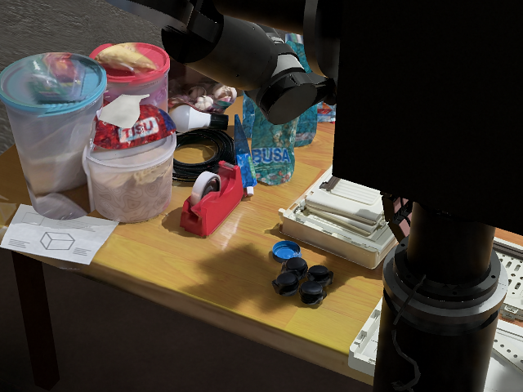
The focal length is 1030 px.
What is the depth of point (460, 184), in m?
1.261
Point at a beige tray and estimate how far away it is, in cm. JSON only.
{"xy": [310, 238], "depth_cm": 210.3}
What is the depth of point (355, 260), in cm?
206.6
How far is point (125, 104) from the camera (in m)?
2.092
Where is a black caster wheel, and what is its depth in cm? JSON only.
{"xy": [309, 291], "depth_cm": 195.8}
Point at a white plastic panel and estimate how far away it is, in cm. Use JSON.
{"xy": [383, 240], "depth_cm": 205.1}
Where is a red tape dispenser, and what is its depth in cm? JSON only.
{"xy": [226, 191], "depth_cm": 218.0}
